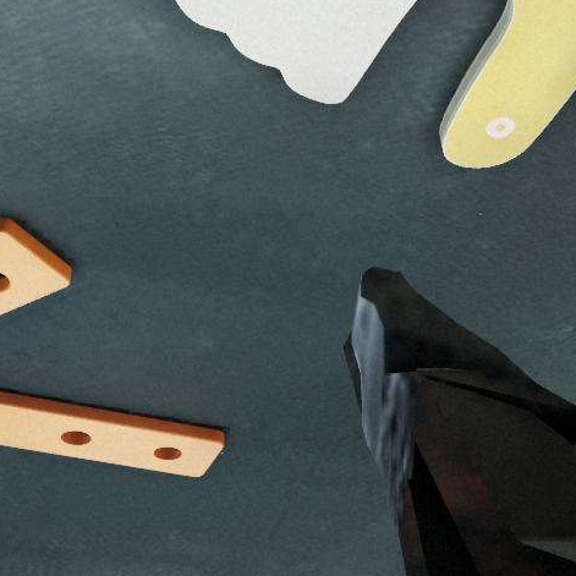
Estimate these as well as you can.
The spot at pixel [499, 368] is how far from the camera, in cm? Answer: 10.8 cm
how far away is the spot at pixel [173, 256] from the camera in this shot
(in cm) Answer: 27.8 cm
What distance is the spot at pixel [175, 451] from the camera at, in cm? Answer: 37.2 cm
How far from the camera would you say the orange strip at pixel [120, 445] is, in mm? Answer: 360 mm
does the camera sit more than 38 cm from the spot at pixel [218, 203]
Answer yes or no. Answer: no
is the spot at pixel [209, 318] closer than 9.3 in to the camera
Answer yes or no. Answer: no
